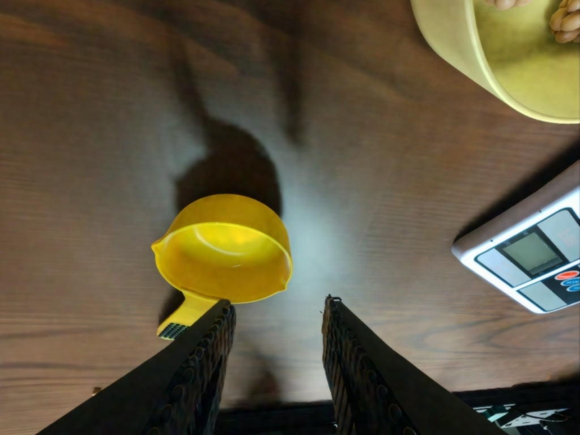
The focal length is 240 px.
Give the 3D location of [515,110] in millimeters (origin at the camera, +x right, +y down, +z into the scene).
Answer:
(115, -55, 121)

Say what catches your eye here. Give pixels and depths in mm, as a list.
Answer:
- yellow measuring scoop (249,266): 152 mm

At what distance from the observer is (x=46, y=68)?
0.090 metres

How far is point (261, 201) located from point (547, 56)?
0.141 m

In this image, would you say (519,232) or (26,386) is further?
(26,386)

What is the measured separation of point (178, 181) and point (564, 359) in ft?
1.819

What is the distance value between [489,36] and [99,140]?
0.173 m

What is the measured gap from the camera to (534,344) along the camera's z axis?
11.77 inches

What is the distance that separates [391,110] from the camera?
114mm

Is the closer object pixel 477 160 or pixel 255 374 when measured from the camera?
pixel 477 160

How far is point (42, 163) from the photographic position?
10.9 centimetres

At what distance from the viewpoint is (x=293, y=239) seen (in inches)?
6.04

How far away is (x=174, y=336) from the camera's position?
0.180m

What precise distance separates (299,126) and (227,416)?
14.68 inches

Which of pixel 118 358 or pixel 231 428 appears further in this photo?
pixel 231 428

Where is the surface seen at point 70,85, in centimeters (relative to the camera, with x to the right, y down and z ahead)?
(-8.7, -5.2, 9.4)

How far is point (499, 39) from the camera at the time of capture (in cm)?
9.9

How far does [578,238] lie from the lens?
0.152m
